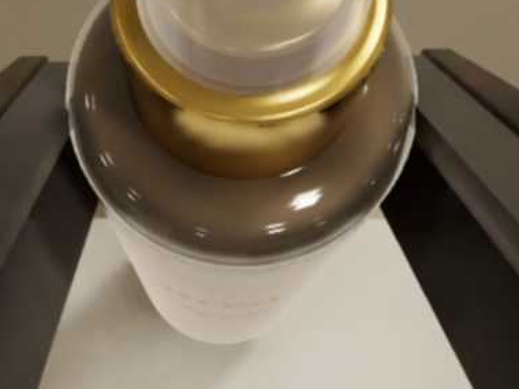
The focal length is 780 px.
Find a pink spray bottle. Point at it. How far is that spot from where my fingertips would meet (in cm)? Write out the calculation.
Where the fingertips would meet: at (233, 117), depth ≈ 11.9 cm
Pink spray bottle: at (292, 167), depth ≈ 8.2 cm
Forward = object depth − fingertip depth = 8.2 − 11.9 = -3.7 cm
Right of the fingertips ≈ 0.4 cm
Down from the fingertips ≈ 0.7 cm
Straight-line distance = √(forward² + right² + down²) = √((-3.7)² + 0.4² + 0.7²) = 3.8 cm
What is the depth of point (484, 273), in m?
0.08
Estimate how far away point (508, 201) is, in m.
0.06
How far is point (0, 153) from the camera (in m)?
0.08
